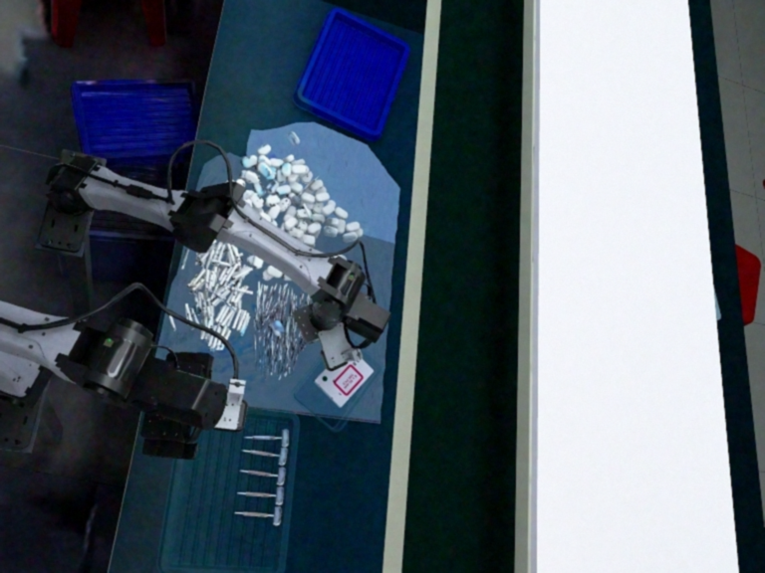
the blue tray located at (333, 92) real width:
0.22 m.
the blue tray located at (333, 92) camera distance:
1.60 m.
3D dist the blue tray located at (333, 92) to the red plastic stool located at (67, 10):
1.02 m.
